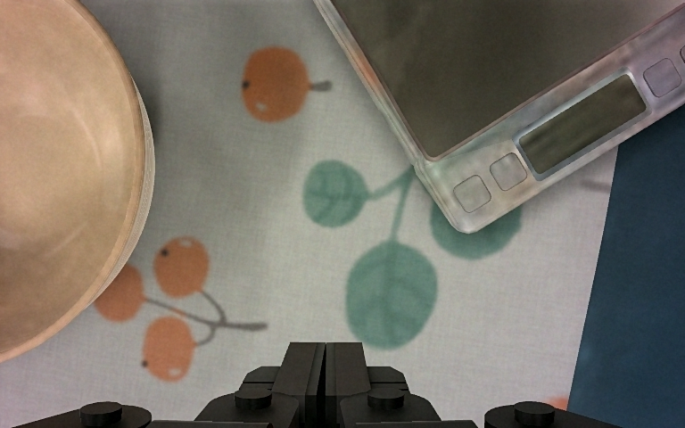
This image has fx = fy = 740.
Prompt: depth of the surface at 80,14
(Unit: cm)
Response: 20.5 cm

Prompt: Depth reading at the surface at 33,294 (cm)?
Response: 24.5 cm

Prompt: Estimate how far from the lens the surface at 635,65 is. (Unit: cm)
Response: 23.7 cm

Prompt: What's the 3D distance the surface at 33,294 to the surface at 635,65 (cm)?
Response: 20.9 cm

